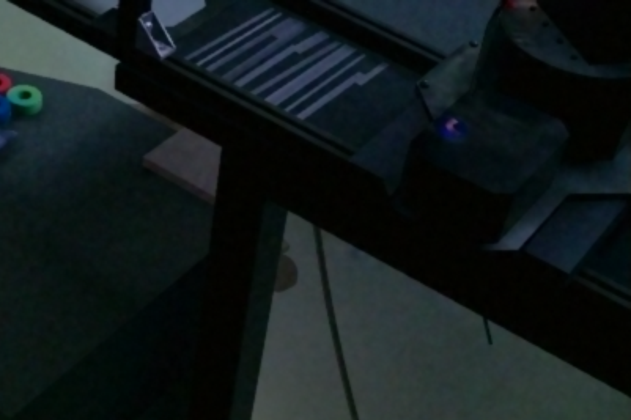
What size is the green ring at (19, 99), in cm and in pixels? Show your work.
Real size ≈ 3.4 cm
Edge pixels: (9, 100), (42, 100)
Apparent size = 42 - 9 = 33 px
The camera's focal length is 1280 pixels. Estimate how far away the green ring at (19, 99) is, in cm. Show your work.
Depth = focal length · real size / apparent size = 1280 · 3.4 / 33 = 131.9 cm
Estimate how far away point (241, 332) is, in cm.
121.4
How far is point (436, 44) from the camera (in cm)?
115.0
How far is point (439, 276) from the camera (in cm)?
104.0
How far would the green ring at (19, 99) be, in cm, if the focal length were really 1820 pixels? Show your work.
Depth = focal length · real size / apparent size = 1820 · 3.4 / 33 = 187.5 cm
